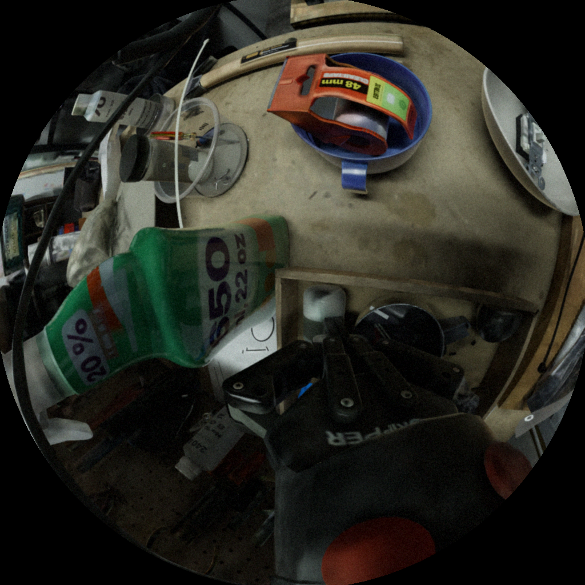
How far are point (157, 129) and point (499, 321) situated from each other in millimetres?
507

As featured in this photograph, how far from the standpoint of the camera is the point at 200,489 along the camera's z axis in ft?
0.606

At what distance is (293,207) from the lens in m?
0.187

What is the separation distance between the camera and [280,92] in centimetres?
9.2

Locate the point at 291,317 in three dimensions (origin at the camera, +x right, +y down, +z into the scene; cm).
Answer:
(-0.1, 2.5, 20.2)

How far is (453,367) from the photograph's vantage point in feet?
0.270

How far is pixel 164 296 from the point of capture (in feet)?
0.287

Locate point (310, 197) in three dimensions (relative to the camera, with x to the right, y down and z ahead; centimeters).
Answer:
(1.7, -8.9, 17.7)

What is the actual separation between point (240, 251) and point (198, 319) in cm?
5.3

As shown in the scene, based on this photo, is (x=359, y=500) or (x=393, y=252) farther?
(x=393, y=252)

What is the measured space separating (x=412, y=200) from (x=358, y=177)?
0.198ft

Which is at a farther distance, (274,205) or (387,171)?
(274,205)

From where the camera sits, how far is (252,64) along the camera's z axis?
12.8cm

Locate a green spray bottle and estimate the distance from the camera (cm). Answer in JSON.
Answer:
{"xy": [153, 285], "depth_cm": 8.3}

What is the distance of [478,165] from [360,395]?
0.206 m

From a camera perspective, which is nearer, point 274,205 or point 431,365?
point 431,365

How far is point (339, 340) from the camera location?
0.119 m

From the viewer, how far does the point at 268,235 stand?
166 millimetres

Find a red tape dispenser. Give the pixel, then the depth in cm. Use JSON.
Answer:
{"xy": [357, 120], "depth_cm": 9.9}

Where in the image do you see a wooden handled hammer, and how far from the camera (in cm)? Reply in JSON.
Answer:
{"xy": [205, 77], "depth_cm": 14.6}
